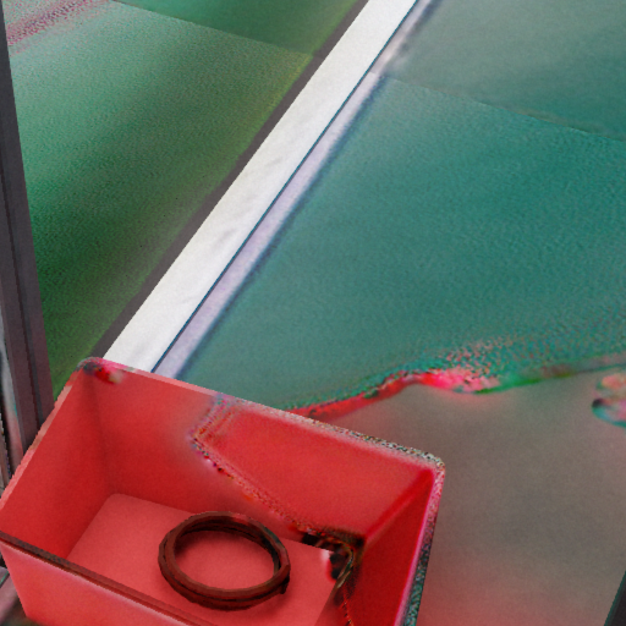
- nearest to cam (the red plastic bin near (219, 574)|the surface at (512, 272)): The red plastic bin near (219, 574).
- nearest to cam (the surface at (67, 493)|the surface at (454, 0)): The surface at (67, 493).
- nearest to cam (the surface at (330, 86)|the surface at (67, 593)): The surface at (67, 593).
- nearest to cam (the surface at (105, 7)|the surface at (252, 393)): The surface at (252, 393).
